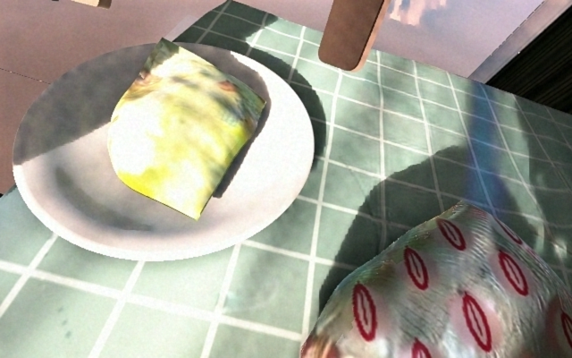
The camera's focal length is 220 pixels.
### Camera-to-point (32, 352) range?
~4in

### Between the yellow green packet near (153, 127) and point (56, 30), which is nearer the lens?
The yellow green packet near (153, 127)

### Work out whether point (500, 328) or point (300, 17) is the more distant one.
Point (300, 17)

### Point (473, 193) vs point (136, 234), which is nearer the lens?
Point (136, 234)

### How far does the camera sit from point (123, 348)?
~4in

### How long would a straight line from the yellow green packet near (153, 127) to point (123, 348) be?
~4in

